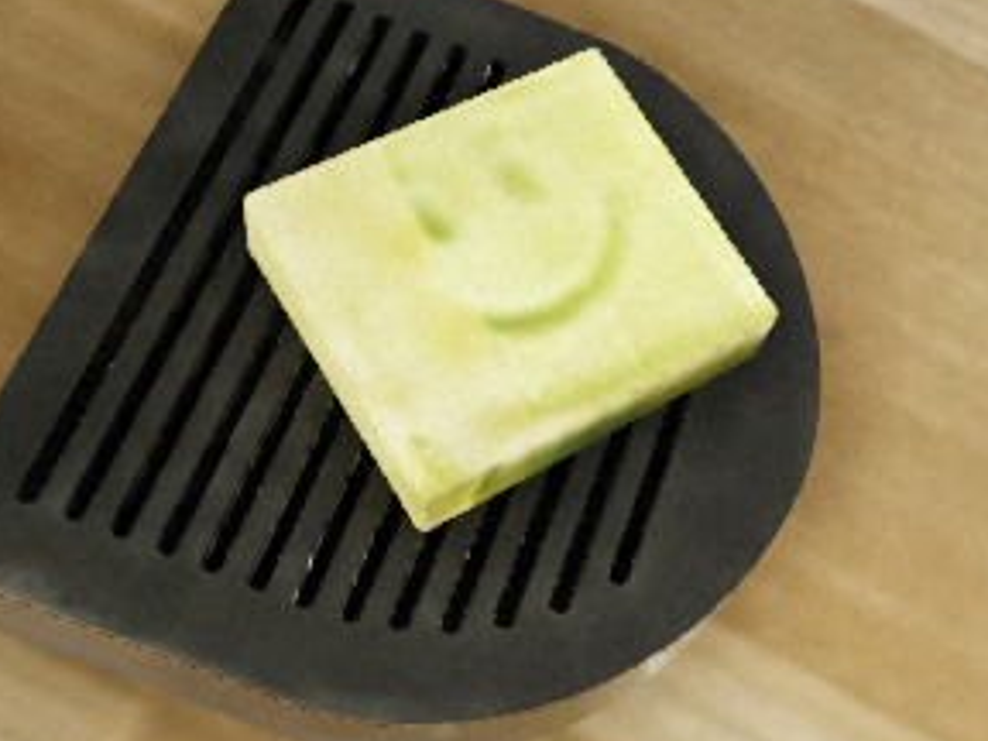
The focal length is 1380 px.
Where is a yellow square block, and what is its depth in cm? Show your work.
Location: (540, 238)
Endpoints: (322, 372), (685, 175)
Apparent size = √((685 − 322)² + (372 − 175)²) = 413 px
True size ≈ 6.1 cm
Depth = focal length × true size ÷ apparent size = 1380 × 6.1 ÷ 413 = 20.4 cm
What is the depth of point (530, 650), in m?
0.187
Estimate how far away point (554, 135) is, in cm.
20.1
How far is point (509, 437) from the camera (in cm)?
18.3
